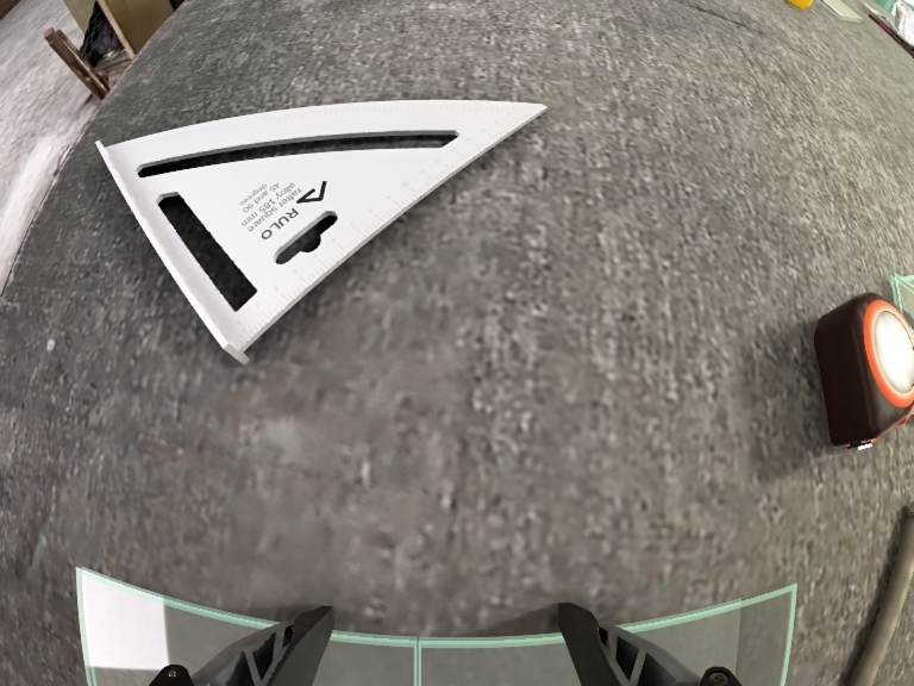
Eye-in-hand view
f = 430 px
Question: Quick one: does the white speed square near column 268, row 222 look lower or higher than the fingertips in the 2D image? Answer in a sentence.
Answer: The white speed square near column 268, row 222 is higher in the 2D image.

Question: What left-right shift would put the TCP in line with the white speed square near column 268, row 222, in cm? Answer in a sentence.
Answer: To line the gripper up with the white speed square near column 268, row 222, it needs to move 7.7 centimetres to the left.

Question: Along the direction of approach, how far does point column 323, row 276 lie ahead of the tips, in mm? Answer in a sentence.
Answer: The forward distance from the fingertips along the gripper's pointing direction to point column 323, row 276 is 38 millimetres.

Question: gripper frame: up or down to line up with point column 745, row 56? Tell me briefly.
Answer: Move up.

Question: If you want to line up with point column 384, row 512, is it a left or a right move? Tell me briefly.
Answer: Measured against the claw, point column 384, row 512 lies left.

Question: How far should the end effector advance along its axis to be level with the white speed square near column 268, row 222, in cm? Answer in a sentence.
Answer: Along where the gripper points, the separation between its tips and the white speed square near column 268, row 222 is 4.5 centimetres.

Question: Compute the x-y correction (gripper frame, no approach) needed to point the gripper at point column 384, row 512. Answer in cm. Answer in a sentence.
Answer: The gripper should go 2.2 centimetres to the left and 4.0 centimetres up.

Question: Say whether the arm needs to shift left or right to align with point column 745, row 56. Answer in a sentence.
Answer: For alignment with point column 745, row 56, the direction of travel is right.

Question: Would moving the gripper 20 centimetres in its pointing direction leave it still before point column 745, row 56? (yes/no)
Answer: no

